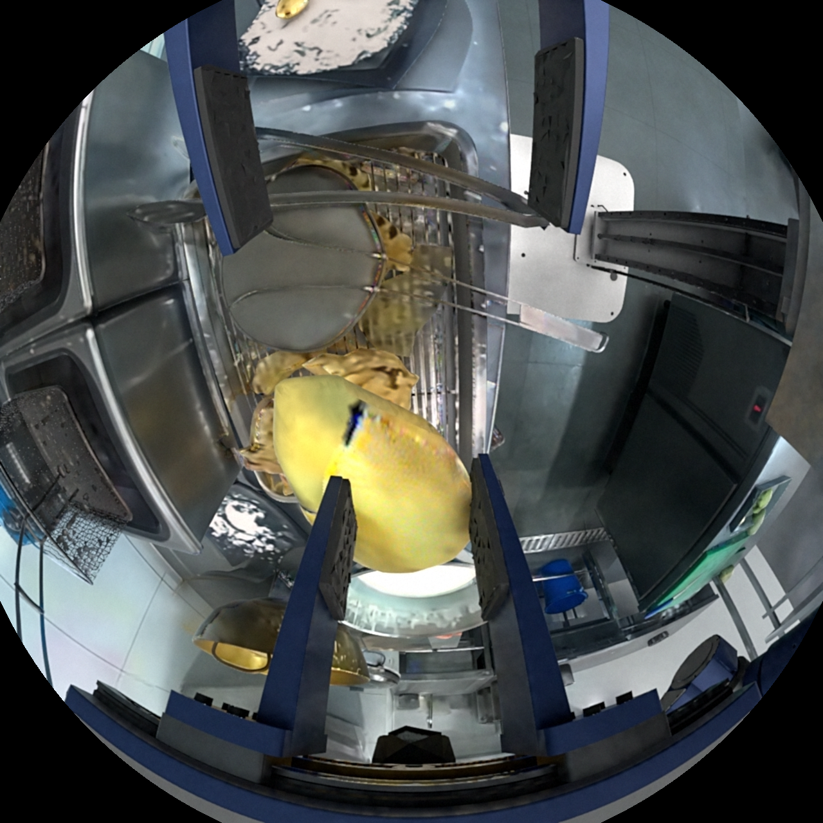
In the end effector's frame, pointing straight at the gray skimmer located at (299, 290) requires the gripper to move up.
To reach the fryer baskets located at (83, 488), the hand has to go left.
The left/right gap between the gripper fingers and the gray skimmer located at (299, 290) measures 98 millimeters to the left.
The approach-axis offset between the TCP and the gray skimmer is 179 millimeters.
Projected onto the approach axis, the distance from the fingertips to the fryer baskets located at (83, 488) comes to 65 millimeters.
